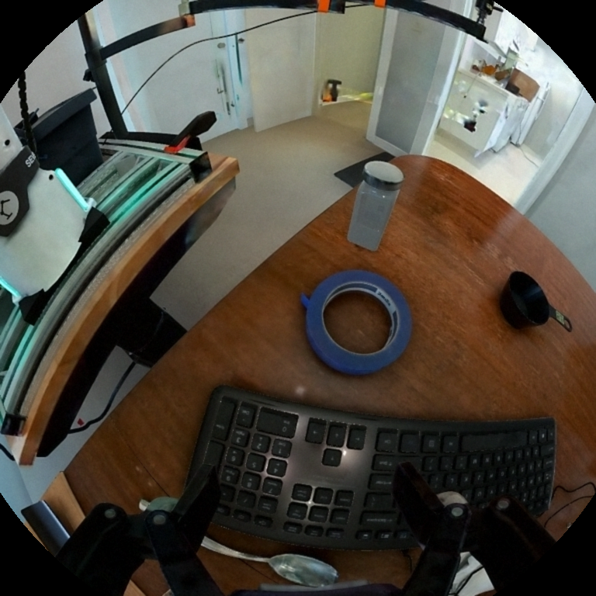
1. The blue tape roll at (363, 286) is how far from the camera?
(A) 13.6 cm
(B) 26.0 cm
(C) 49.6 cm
B
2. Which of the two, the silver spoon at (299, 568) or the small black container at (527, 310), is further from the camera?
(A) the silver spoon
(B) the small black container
B
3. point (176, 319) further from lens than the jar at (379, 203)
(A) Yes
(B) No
A
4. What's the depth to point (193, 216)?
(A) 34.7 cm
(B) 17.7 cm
A
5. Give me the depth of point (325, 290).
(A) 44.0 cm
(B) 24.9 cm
B
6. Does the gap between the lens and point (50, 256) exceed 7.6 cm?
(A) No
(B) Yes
B
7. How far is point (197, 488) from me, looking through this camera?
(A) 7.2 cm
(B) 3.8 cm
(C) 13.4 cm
A
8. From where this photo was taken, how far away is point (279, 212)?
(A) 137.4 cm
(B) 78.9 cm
A
